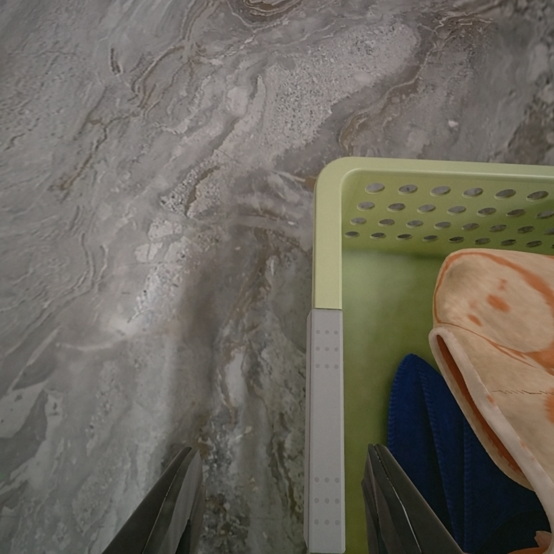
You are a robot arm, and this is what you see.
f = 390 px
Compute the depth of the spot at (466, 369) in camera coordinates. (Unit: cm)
13 centimeters
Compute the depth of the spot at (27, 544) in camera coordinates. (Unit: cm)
19 centimeters
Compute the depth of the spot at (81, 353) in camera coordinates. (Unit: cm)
22 centimeters
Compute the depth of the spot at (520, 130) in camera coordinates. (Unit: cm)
27 centimeters
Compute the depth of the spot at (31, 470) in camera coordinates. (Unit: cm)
20 centimeters
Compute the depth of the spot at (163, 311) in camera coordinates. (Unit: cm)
23 centimeters
